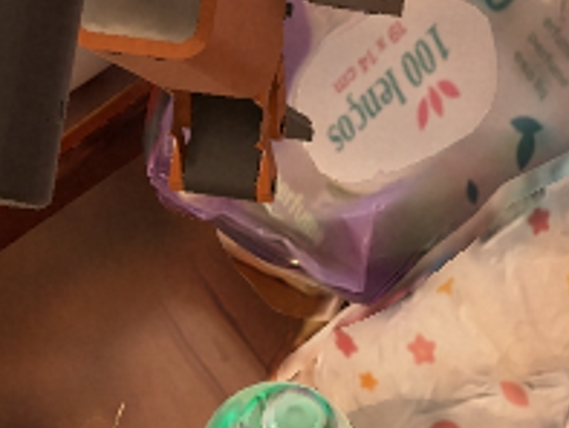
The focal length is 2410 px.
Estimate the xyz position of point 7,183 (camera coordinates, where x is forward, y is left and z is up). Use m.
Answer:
(0.459, 0.053, 0.006)

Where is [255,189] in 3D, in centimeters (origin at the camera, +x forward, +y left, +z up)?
(72.0, 0.9, 0.7)

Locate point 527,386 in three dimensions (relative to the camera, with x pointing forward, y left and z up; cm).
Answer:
(87.4, -8.8, -6.3)

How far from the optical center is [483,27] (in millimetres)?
961

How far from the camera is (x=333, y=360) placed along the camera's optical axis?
901 millimetres

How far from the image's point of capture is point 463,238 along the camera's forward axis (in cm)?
90.0

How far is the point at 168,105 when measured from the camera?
931 millimetres

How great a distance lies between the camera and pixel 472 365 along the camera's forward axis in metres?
0.874

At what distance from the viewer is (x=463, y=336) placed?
87.7 cm

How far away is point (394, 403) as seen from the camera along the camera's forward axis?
88.3cm

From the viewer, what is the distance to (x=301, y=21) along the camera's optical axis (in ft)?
3.142

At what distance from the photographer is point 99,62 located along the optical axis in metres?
0.952

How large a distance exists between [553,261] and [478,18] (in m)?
0.127
